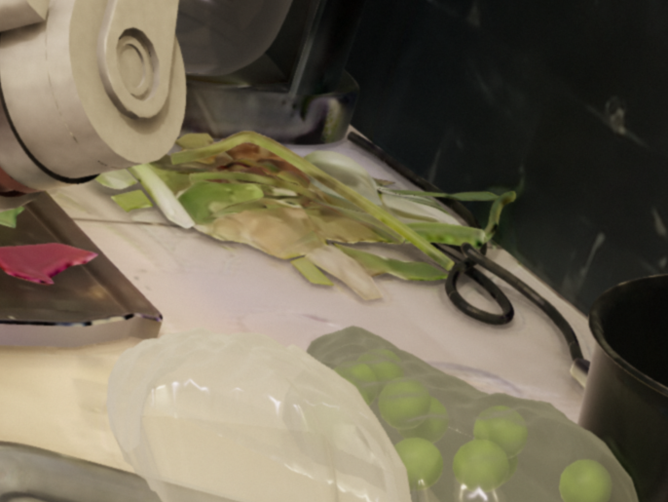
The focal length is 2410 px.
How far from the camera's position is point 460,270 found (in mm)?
1391

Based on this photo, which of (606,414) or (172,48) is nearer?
(172,48)

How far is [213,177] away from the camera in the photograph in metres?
1.385

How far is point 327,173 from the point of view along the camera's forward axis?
1431 mm

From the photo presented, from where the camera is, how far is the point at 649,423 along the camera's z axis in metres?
1.098

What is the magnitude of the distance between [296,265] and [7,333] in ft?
0.823

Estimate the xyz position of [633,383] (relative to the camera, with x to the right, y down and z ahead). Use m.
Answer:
(0.138, 0.061, 1.105)

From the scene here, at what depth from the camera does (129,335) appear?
1183 mm

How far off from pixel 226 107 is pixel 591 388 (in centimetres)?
41.9

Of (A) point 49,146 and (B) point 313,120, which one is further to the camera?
(B) point 313,120

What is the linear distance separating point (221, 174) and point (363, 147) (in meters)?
0.194

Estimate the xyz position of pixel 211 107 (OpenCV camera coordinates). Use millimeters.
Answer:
(-75, -88, 1481)

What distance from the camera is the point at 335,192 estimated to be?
143.2 centimetres

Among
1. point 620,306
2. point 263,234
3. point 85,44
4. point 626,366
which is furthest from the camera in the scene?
point 263,234

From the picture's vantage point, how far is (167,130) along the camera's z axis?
81.2cm

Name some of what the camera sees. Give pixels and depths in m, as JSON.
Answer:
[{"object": "black power cord", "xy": [461, 268], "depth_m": 1.393}, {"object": "clear plastic bag", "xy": [314, 457], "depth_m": 0.990}, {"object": "pale vegetable scrap", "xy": [341, 264], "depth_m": 1.359}]

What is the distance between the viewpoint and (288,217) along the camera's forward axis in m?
1.368

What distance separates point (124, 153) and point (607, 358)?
0.401 meters
